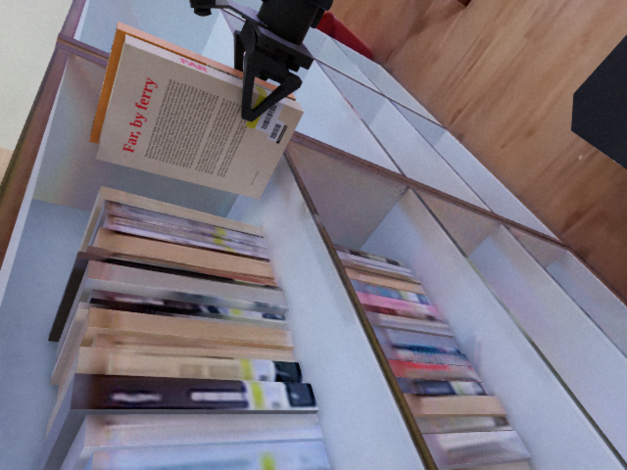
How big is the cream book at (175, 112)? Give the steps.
Real span ≈ 20.9 cm
Edges: (109, 96), (288, 141)
Span in the image = √((288 - 109)² + (141 - 96)²) = 185 px
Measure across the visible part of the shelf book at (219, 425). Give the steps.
Real span ≈ 20.4 cm
Edges: (72, 443), (316, 414)
Span in the image = √((316 - 72)² + (443 - 414)²) = 246 px
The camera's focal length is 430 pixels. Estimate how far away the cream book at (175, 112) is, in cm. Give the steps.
Depth = focal length × real span / span in the image = 430 × 20.9 / 185 = 48.6 cm
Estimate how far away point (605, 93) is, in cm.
89.9
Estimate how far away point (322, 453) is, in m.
0.392
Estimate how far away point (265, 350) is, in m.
0.458
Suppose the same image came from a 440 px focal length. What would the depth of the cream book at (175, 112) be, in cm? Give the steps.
Depth = focal length × real span / span in the image = 440 × 20.9 / 185 = 49.7 cm
